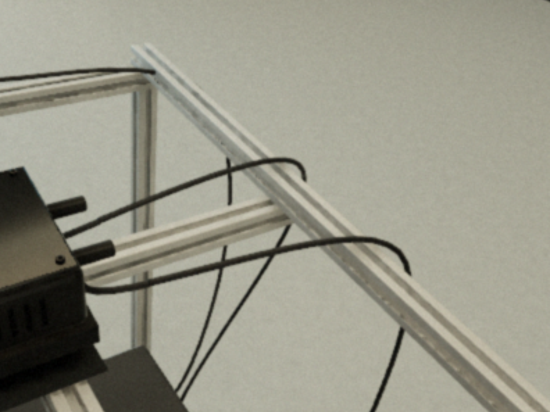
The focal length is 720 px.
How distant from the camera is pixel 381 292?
46.5 centimetres

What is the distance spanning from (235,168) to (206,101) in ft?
0.442

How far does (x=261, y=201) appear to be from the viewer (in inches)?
21.27

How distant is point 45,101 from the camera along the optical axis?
64.7 cm

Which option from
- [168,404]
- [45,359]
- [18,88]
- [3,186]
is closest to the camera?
[45,359]

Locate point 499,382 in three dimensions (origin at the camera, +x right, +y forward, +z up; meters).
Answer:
(0.123, 0.396, -0.097)

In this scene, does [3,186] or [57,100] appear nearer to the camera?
[3,186]

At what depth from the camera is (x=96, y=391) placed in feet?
2.568

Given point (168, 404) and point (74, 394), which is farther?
point (168, 404)

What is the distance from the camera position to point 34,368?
1.173 feet

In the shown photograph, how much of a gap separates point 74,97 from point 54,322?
37.0cm

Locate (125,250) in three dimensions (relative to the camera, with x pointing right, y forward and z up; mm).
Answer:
(-100, 477, -30)

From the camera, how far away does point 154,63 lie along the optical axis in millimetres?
662

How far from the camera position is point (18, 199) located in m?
0.358

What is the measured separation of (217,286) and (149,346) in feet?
0.591

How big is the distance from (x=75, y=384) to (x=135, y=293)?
508 mm

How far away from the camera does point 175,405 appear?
2.561 feet

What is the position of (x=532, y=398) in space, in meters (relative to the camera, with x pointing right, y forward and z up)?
(0.140, 0.391, -0.105)

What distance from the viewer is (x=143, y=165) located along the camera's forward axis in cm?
75.3

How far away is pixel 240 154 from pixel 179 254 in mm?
104

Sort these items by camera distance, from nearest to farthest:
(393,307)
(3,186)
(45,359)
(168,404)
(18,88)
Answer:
(45,359) < (3,186) < (393,307) < (18,88) < (168,404)

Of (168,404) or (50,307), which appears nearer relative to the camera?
(50,307)

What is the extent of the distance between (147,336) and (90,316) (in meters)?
0.576
